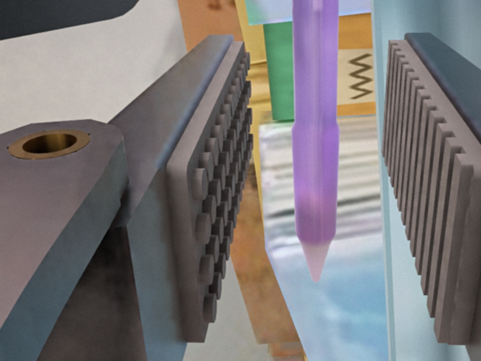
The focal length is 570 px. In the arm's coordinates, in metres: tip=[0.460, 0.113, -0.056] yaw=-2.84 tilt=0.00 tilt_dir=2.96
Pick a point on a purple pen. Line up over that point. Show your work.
Purple pen: at (317, 233)
Where the gripper would land: (316, 71)
Error right in the picture ≈ 0.001 m
Error up in the picture ≈ -0.040 m
Picture right, in the arm's axes = (cos(yaw), sin(yaw)) = (cos(-2.84), sin(-2.84)) = (-0.955, -0.297)
Picture up, in the arm's axes = (-sin(yaw), cos(yaw)) = (0.297, -0.955)
Move = error right × picture right + error up × picture up = 0.001 × (-0.955, -0.297) + (-0.040) × (0.297, -0.955) = (-0.013, 0.038) m
New position = tip + move = (0.460, 0.113) + (-0.013, 0.038) = (0.447, 0.151) m
Length of the move = √((-0.013)² + 0.038²) = 0.040 m
Lined up before the move (within 0.02 m)? 0.040 ≥ 0.02, so no
